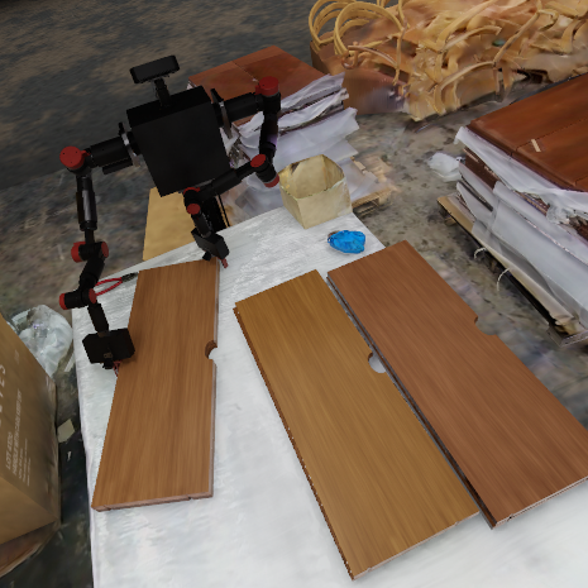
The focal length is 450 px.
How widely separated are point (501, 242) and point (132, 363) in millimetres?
1852

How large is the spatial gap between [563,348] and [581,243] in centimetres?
52.0

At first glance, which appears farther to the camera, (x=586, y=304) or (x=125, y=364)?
(x=586, y=304)

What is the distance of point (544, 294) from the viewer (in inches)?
88.18

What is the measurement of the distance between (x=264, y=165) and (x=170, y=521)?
1089 mm

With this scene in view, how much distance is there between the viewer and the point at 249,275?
1733 millimetres

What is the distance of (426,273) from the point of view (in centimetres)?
154.7

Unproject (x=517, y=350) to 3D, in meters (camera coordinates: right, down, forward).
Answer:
(1.028, 0.255, 2.186)

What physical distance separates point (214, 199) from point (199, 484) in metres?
1.280

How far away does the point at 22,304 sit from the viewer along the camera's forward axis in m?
2.880

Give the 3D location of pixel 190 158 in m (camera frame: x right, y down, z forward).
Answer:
(-0.385, -0.502, 1.624)

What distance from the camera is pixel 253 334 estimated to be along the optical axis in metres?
1.487

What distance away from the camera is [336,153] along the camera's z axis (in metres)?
2.571

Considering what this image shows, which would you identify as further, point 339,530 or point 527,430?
point 527,430

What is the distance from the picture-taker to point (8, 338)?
195.8 centimetres

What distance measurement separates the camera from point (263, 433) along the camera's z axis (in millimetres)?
1323

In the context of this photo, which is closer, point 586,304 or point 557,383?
point 586,304
